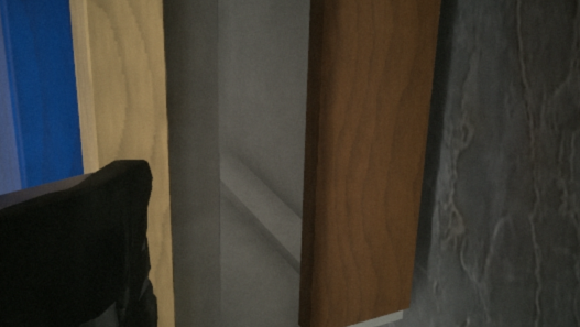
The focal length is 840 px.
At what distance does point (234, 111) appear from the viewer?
0.268m

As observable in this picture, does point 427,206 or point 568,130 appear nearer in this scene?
point 568,130

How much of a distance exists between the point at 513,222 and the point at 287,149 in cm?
7.6

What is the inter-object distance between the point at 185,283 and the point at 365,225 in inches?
2.33

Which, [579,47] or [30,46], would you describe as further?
[579,47]

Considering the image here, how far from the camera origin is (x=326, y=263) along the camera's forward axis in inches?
7.38

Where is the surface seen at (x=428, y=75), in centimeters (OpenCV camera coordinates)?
(3.0, -1.9, 18.0)

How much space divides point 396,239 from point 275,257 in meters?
0.045

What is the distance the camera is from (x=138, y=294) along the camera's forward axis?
8.1 centimetres

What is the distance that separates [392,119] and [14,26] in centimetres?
8.8

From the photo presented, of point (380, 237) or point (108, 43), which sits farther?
point (380, 237)

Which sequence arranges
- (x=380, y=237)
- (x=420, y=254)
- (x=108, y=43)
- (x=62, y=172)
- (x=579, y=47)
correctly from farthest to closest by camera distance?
(x=420, y=254) > (x=380, y=237) > (x=579, y=47) > (x=62, y=172) > (x=108, y=43)

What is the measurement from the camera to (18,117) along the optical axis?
0.397ft

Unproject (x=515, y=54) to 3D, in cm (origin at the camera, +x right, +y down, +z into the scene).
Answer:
(4.6, -2.2, 17.1)

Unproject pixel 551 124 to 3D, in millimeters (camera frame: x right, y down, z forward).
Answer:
(52, -8, 165)

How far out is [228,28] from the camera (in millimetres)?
261

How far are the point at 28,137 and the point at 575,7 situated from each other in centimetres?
9.9

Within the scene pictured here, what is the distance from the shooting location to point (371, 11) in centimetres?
16.6

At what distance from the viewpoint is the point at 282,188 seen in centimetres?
24.5

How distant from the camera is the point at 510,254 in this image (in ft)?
0.603

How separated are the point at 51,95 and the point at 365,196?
3.28 inches

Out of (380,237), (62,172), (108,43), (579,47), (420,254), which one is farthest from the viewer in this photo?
(420,254)

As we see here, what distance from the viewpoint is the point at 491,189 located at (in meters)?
0.186
